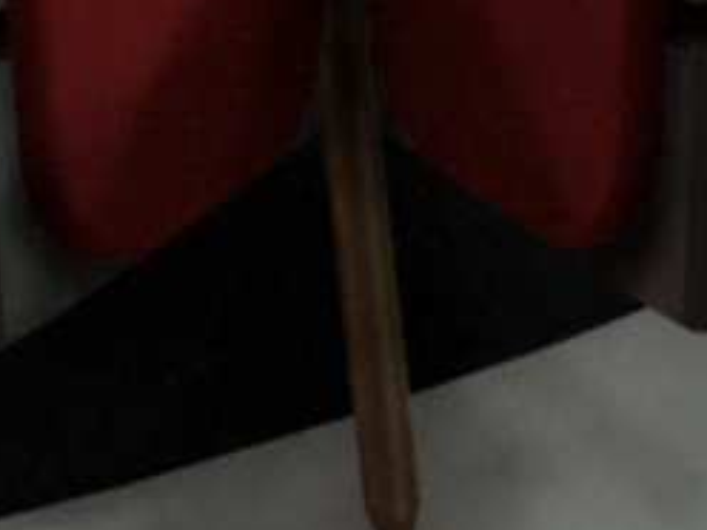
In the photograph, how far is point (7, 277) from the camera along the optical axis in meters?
0.103

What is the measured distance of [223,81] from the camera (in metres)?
0.115

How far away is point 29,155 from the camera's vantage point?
0.102 meters

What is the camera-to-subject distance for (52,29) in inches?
3.89

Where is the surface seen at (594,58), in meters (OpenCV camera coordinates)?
(0.013, -0.011, 0.102)

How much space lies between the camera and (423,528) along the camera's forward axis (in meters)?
0.132

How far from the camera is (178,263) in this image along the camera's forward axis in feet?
0.486

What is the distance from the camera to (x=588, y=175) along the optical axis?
0.105 m

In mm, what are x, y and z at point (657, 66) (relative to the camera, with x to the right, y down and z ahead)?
(16, -10, 100)

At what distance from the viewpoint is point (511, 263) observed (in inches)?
5.86

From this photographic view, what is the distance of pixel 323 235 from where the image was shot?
0.494ft
